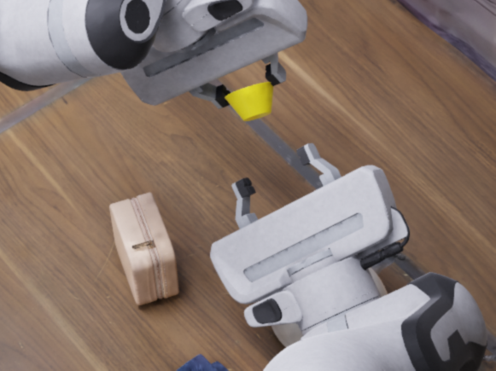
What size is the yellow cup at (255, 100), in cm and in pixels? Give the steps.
Physical span ≈ 4.3 cm
Opposite edges: (234, 108), (273, 95)
Span in pixels = √((273 - 234)² + (108 - 95)²) = 41 px
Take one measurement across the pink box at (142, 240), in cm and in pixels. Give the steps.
Physical span ≈ 12.1 cm
Opposite edges: (128, 198), (161, 298)
Span in pixels = √((161 - 128)² + (298 - 198)²) = 105 px
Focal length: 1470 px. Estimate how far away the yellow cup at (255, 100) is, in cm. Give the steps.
Depth = focal length · physical span / span in pixels = 1470 · 4.3 / 41 = 154.2 cm
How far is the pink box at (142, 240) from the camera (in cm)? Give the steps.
Depth = focal length · physical span / span in pixels = 1470 · 12.1 / 105 = 169.4 cm
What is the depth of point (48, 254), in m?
1.721
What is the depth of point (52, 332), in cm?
166.1
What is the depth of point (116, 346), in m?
1.650
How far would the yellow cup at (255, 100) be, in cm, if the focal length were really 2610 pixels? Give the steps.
Depth = focal length · physical span / span in pixels = 2610 · 4.3 / 41 = 273.7 cm
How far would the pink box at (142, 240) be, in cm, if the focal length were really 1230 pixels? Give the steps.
Depth = focal length · physical span / span in pixels = 1230 · 12.1 / 105 = 141.7 cm
